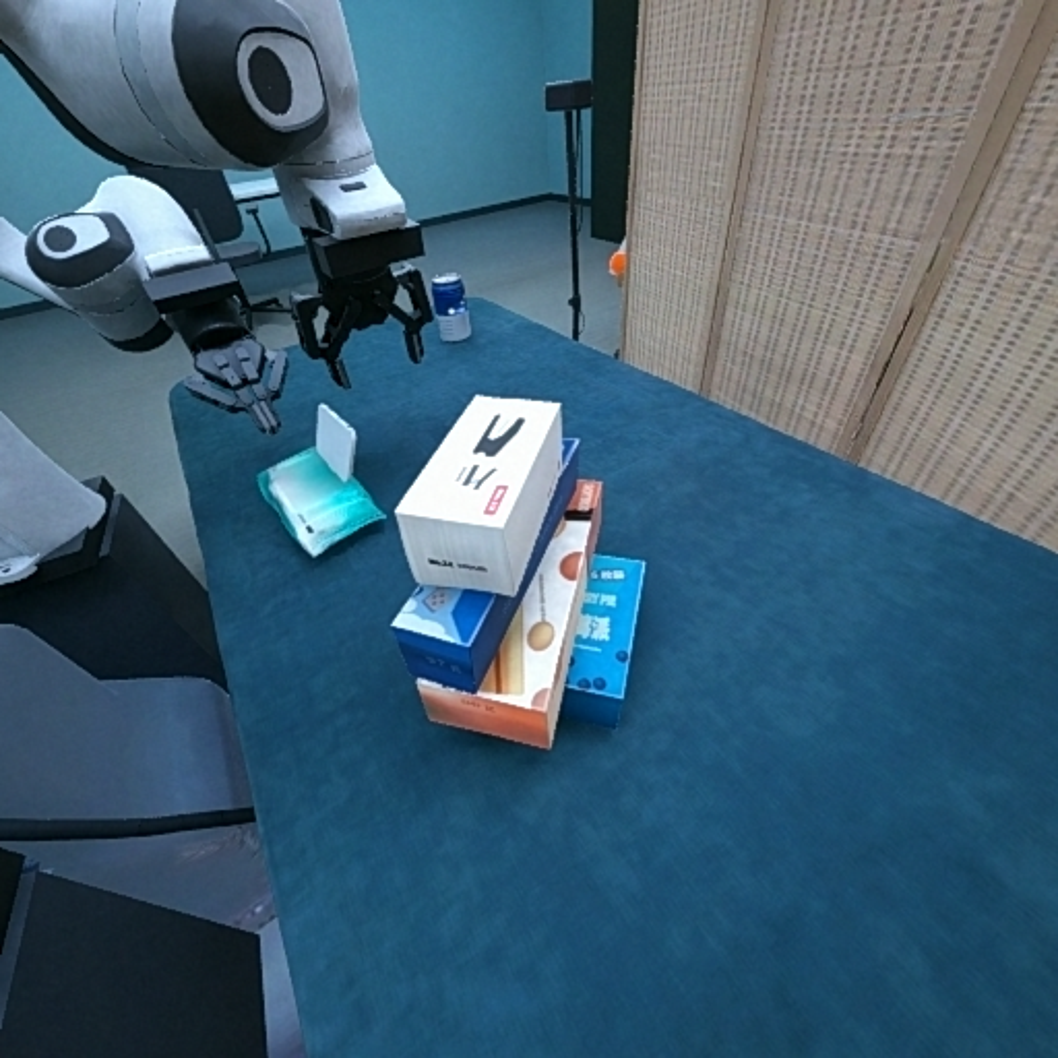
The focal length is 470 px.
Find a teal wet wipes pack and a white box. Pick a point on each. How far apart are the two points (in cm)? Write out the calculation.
Teal wet wipes pack: at (333, 494), depth ≈ 55.3 cm
White box: at (501, 499), depth ≈ 25.2 cm
Offset across the image ≈ 21.6 cm
Depth offset = 55.3 − 25.2 = 30.1 cm
Straight-line distance = √(offset across the image² + depth offset²) = √(21.6² + 30.1²) = 37.0 cm
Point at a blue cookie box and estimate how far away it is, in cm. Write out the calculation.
Location: (616, 614)
Opposite edges: (587, 722), (620, 558)
Size in the image = √((620 − 587)² + (722 − 558)²) = 167 px
Real size ≈ 14.3 cm
Depth = focal length × real size / size in the image = 470 × 14.3 / 167 = 40.2 cm
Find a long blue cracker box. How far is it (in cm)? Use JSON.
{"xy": [443, 635], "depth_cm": 25.9}
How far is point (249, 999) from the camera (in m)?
0.492
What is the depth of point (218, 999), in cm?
44.9
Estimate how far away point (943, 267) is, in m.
0.785
